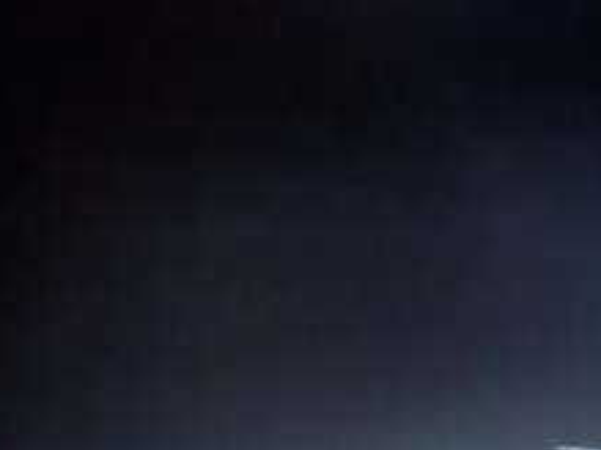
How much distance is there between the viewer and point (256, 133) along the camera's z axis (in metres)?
1.123

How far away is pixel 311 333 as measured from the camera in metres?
1.055

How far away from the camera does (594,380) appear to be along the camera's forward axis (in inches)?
41.40

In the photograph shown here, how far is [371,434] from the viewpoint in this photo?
102.5cm

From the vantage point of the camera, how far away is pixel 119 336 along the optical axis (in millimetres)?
1045

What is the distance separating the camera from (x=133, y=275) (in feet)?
3.498

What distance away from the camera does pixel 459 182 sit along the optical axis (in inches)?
43.86

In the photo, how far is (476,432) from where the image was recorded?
103.0 cm
